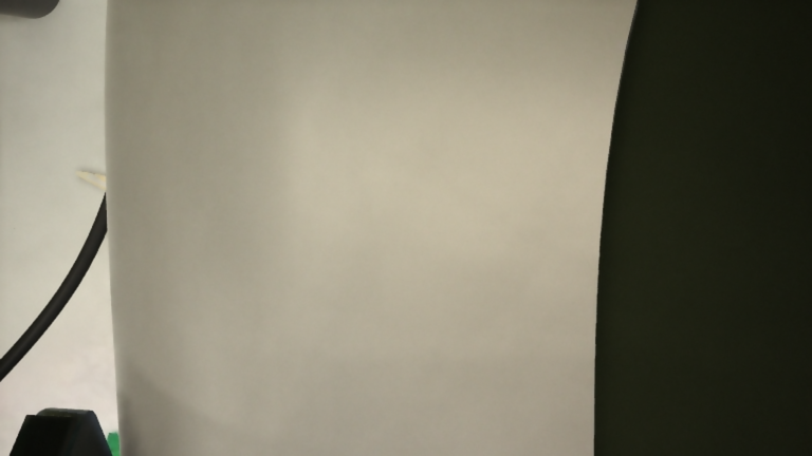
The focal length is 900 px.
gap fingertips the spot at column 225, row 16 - 6 cm.
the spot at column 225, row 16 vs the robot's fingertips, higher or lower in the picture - Higher.
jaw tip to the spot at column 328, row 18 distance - 5 cm.
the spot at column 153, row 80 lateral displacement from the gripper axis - 3 cm left.
